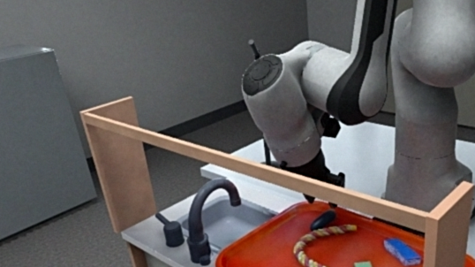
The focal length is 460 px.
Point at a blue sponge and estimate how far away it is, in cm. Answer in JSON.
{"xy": [399, 247], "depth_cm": 83.8}
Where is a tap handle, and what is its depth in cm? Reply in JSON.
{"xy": [170, 232], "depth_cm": 91.9}
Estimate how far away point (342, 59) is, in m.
0.677
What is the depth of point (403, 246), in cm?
84.0
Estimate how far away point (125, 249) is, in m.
2.267
